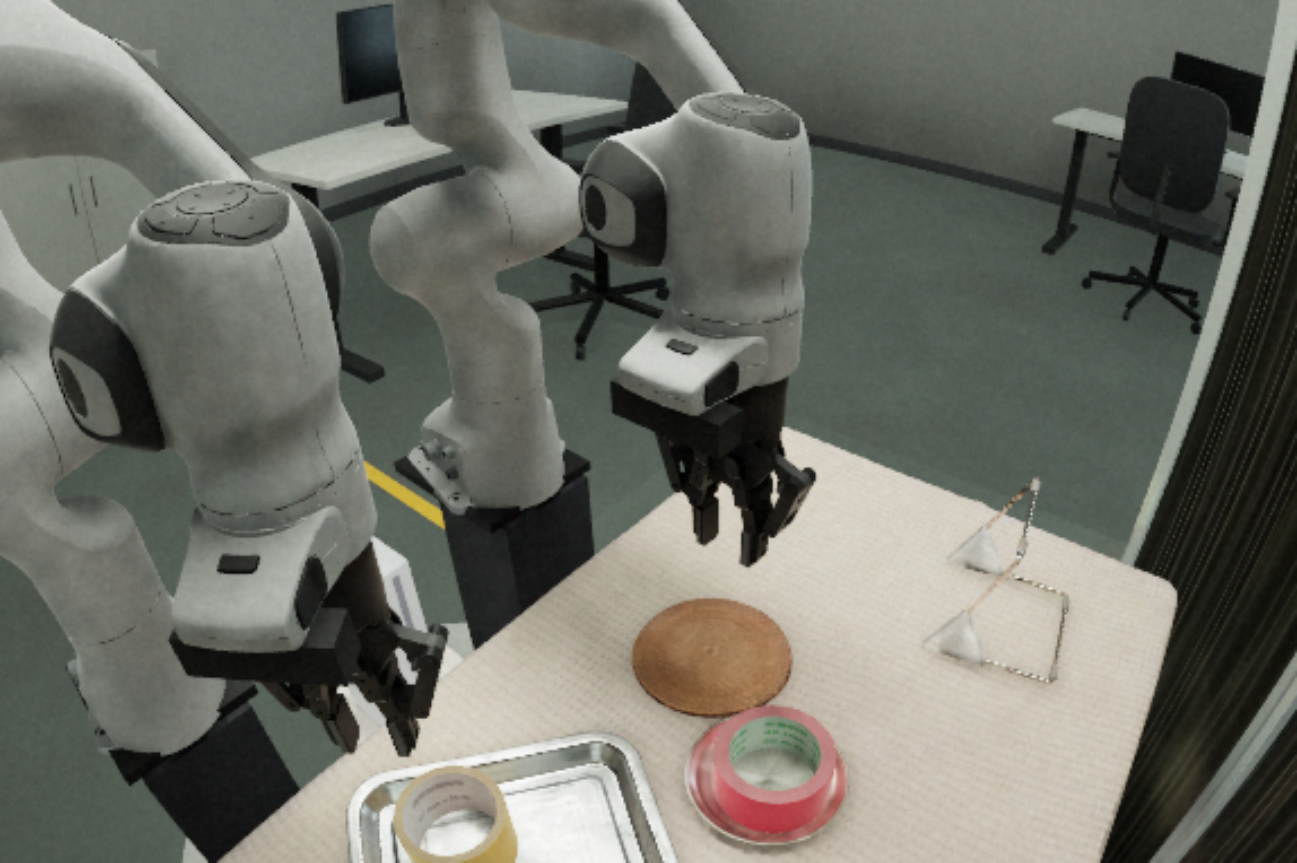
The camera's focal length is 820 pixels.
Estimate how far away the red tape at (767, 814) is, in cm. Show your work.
Physical size: about 9.8 cm
Edge pixels: (714, 769), (836, 769)
Size in pixels = 836 - 714 = 122 px
Distance from the camera = focal length * physical size / size in pixels = 820 * 9.8 / 122 = 65.9 cm
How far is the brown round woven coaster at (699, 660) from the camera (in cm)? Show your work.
Physical size: about 15.5 cm
Edge pixels: (633, 658), (792, 658)
Size in pixels = 792 - 633 = 159 px
Distance from the camera = focal length * physical size / size in pixels = 820 * 15.5 / 159 = 79.9 cm
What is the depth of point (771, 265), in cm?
48.6
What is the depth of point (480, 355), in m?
0.842
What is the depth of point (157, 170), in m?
0.367
